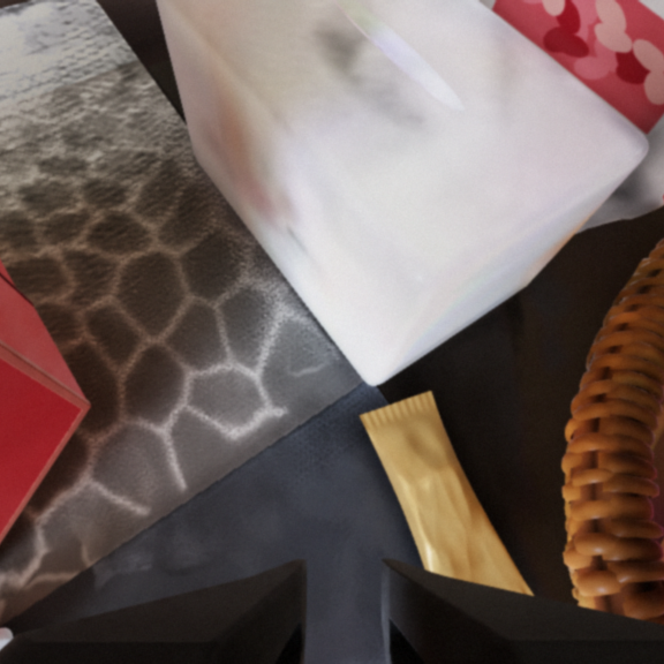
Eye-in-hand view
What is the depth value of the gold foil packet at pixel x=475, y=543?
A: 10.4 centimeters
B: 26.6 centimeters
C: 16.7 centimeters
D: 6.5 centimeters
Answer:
C: 16.7 centimeters
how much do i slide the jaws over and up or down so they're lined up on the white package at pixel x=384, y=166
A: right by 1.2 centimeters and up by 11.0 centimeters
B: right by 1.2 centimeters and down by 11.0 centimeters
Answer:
A: right by 1.2 centimeters and up by 11.0 centimeters
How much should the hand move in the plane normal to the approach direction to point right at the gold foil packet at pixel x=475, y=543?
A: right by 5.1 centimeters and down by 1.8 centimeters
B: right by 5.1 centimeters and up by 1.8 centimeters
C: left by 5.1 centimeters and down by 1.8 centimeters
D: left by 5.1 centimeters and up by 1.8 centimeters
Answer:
A: right by 5.1 centimeters and down by 1.8 centimeters
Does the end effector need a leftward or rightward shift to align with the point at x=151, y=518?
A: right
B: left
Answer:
B: left
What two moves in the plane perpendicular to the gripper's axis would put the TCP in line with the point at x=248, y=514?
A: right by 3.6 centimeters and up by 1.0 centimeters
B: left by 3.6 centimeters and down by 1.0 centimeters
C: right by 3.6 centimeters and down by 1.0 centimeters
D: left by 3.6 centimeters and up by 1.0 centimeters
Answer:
B: left by 3.6 centimeters and down by 1.0 centimeters
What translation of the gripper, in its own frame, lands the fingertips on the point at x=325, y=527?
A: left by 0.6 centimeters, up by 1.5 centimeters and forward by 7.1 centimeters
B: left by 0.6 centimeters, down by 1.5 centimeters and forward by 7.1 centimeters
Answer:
B: left by 0.6 centimeters, down by 1.5 centimeters and forward by 7.1 centimeters
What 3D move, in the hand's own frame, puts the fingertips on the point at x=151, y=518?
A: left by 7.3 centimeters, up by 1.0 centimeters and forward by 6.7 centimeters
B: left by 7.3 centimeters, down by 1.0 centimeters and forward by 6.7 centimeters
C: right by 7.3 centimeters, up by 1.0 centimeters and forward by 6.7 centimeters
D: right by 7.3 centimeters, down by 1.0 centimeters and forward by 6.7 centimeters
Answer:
B: left by 7.3 centimeters, down by 1.0 centimeters and forward by 6.7 centimeters
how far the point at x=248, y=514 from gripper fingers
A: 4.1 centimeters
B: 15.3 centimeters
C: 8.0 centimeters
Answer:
C: 8.0 centimeters
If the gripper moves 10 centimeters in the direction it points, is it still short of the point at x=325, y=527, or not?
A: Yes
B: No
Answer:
B: No
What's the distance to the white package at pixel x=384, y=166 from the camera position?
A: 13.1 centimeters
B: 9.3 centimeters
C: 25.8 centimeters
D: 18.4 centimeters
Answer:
A: 13.1 centimeters
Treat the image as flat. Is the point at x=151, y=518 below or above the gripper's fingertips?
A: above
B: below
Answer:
A: above
